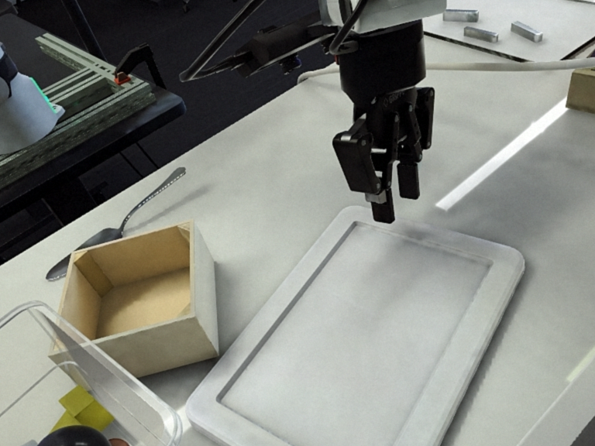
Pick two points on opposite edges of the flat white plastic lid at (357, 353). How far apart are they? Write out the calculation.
True size ≈ 19.7 cm
Edges: (262, 307), (460, 403)
Size in the image = √((460 − 262)² + (403 − 307)²) = 220 px
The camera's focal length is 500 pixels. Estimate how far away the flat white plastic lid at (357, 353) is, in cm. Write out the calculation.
Distance from the camera = focal length × true size / size in the image = 500 × 19.7 / 220 = 44.8 cm
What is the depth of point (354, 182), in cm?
44.1
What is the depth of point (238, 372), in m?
0.434
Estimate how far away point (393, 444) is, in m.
0.369
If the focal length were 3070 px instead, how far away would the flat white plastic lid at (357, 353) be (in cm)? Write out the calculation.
Distance from the camera = focal length × true size / size in the image = 3070 × 19.7 / 220 = 274.9 cm
